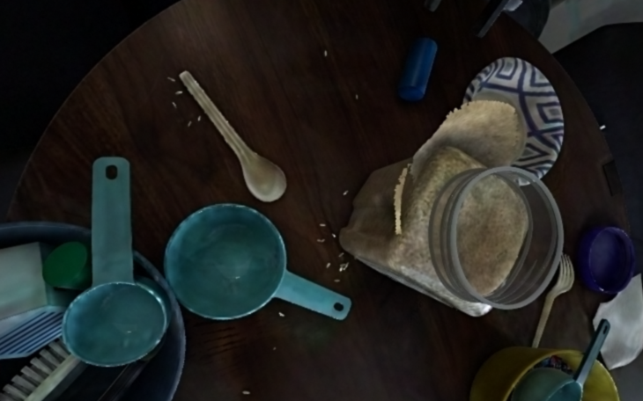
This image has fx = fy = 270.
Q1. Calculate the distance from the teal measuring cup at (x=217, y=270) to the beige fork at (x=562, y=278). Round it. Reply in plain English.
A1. Approximately 43 cm.

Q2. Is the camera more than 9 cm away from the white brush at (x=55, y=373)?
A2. Yes.

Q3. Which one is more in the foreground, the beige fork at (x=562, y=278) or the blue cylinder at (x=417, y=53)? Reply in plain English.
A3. The blue cylinder, I think.

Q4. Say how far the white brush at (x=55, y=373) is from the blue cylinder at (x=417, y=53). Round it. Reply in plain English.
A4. Roughly 42 cm.

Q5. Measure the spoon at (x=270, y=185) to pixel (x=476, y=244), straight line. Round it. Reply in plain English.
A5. About 19 cm apart.

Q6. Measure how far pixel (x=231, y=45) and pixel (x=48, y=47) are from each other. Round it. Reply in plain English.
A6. Roughly 143 cm in a straight line.

